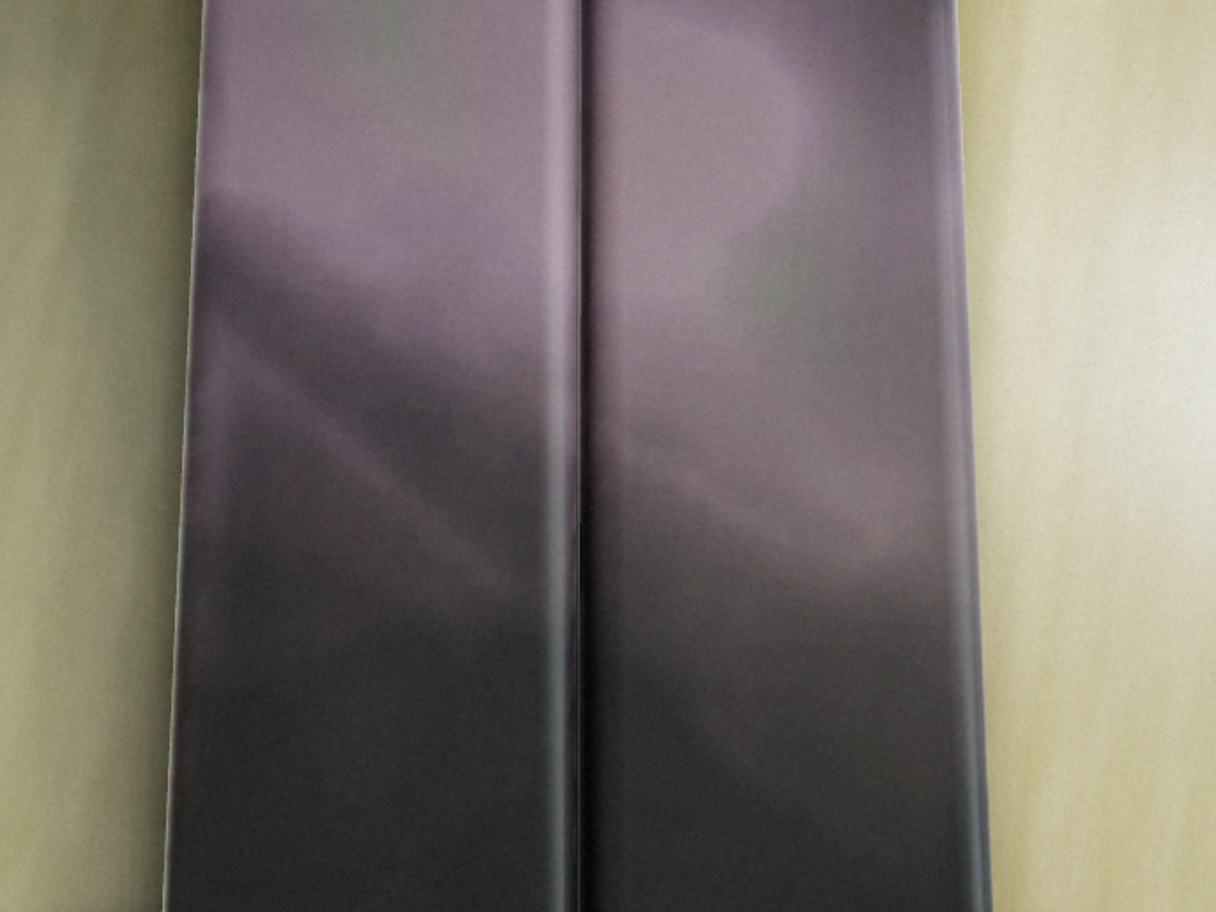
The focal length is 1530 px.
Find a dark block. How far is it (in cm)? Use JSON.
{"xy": [465, 815], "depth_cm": 11.7}
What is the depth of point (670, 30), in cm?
12.8
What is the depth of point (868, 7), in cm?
12.8
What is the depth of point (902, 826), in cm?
11.7
